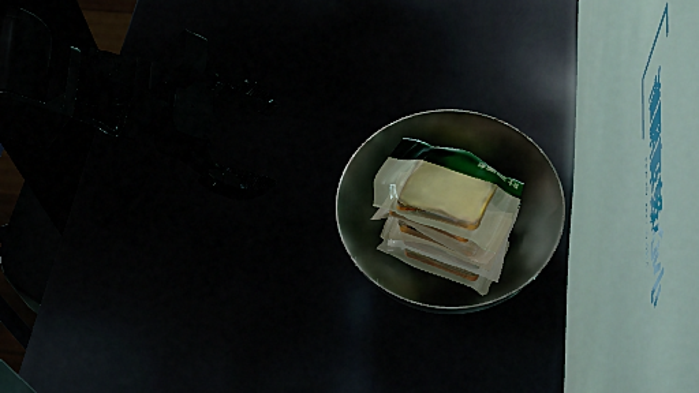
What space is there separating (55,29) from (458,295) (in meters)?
0.696

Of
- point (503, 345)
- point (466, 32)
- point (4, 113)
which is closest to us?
point (4, 113)

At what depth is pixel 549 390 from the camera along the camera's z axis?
1.263 m

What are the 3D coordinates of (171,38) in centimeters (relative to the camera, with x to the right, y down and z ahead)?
(-28.2, -25.0, 158.7)

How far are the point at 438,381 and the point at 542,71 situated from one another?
51.7 cm

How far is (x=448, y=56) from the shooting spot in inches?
60.56

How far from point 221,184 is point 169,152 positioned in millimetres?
74

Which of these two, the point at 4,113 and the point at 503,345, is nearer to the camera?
the point at 4,113

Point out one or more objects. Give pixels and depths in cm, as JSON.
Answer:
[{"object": "wrapped bread pack", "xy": [473, 212], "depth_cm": 118.8}]

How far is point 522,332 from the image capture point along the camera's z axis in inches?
51.39

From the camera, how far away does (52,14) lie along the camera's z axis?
1.441 m

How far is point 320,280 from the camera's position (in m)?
1.360

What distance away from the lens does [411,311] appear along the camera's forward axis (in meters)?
1.329

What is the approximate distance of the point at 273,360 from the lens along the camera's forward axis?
1.306 m

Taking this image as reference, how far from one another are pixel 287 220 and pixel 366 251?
0.503ft

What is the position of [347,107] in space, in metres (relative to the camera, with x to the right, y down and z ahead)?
(-0.003, -0.134, 1.501)

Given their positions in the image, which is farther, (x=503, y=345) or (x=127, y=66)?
(x=503, y=345)

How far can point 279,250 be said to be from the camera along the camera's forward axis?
138.7cm
